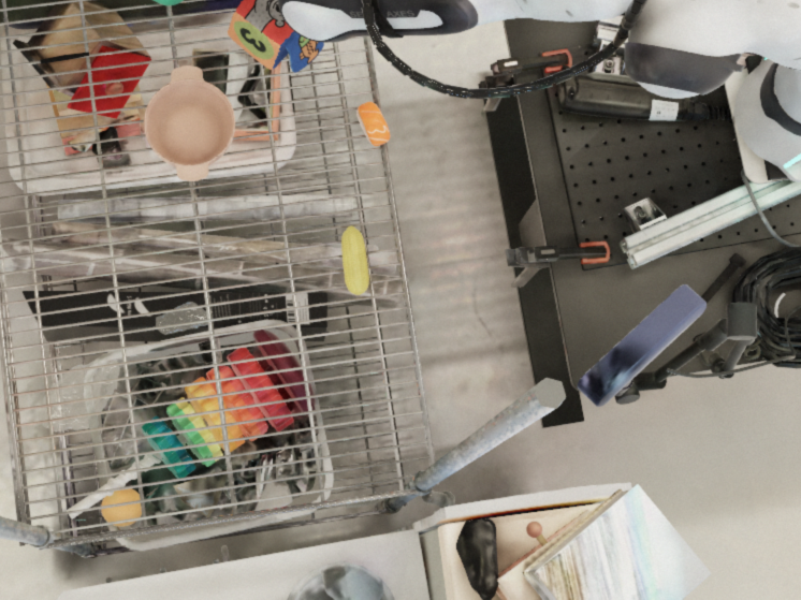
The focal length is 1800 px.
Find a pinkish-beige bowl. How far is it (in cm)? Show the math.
Location: (187, 116)
Edge pixels: (157, 90), (221, 156)
Size in pixels = √((221 - 157)² + (156 - 90)²) = 92 px
True size ≈ 12.3 cm
Depth = focal length × true size / size in pixels = 1800 × 12.3 / 92 = 240.7 cm
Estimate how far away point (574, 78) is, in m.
2.399
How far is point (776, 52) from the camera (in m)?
1.839
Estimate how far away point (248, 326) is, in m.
2.830
